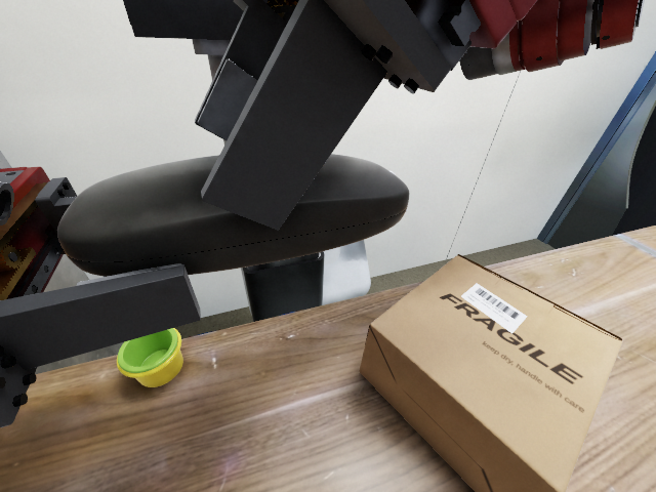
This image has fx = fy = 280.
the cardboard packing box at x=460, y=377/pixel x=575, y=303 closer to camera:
cardboard packing box at x=460, y=377
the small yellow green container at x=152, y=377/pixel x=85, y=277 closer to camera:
small yellow green container at x=152, y=377
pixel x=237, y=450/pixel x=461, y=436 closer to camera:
pixel x=461, y=436
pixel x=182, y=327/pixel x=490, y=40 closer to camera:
pixel x=490, y=40
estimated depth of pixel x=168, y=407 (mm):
263
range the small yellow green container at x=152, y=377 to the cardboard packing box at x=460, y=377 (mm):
272
